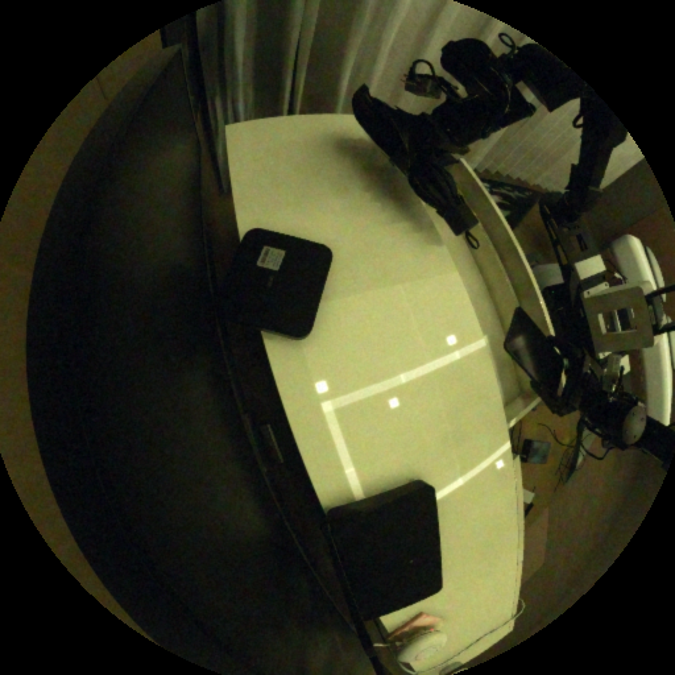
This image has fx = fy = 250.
> Which is at a greater distance from the camera, point [190, 409] or the black flat box at [397, 574]? Return JSON.
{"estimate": "black flat box at [397, 574]"}
> Estimate depth: the black umbrella at [431, 173]. (in cm) Return JSON.
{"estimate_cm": 25.2}
> Depth order question: does point [510, 309] come after the black smartphone at [545, 360] going away from the camera? Return JSON.
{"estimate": true}
> Camera distance of point [514, 386]? (in cm) Return JSON.
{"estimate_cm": 44.9}
> What's the distance from my viewpoint to point [467, 260]? (in cm) Return JSON.
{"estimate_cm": 48.8}
> Looking at this photo, is point [384, 611] or point [595, 303] farther from where the picture was taken? Return JSON.
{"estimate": "point [595, 303]"}
> Compute the depth of point [466, 125] in camera coordinates. (in cm) Return JSON.
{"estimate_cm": 18.6}
